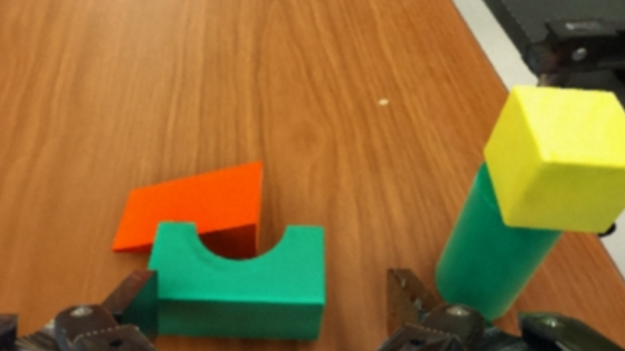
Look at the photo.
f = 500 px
Projected onto the approach axis, the distance from the fingertips to the surface at [306, 140] comes to 8.2 centimetres.
To grasp the surface at [306, 140], the jaws have to slide right.
Aligning the fingers with the surface at [306, 140], as seen in the wrist camera, takes a vertical move of 4.8 centimetres up.
